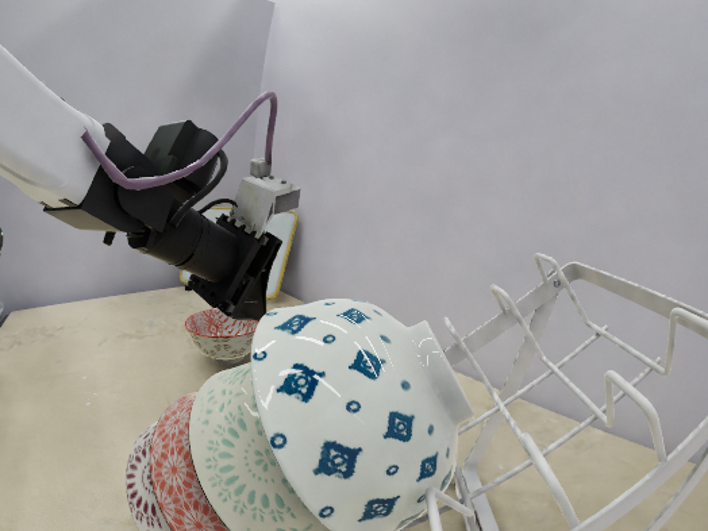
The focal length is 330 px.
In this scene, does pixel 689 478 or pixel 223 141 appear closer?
pixel 689 478

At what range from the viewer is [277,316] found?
129mm

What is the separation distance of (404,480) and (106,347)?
0.546 meters

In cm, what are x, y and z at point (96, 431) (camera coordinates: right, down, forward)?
(-27.9, 16.9, 24.9)

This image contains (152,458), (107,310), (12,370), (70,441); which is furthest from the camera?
(107,310)

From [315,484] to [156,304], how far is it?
71.1 cm

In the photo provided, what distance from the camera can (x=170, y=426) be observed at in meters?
0.129

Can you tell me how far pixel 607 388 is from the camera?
8.6 centimetres

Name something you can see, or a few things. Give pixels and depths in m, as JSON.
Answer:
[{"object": "white wire dish rack", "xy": [704, 431], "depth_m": 0.055}, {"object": "blue patterned bowl", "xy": [385, 424], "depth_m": 0.092}]

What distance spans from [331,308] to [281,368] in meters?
0.032

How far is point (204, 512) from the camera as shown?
0.100 m

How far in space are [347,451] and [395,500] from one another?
0.026m

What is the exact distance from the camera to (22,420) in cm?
21.8

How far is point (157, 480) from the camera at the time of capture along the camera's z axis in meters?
0.107

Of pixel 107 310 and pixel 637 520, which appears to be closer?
pixel 637 520

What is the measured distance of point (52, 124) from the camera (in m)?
0.124

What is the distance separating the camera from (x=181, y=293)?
0.741m

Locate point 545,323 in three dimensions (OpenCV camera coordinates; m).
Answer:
(0.139, 0.041, 0.211)
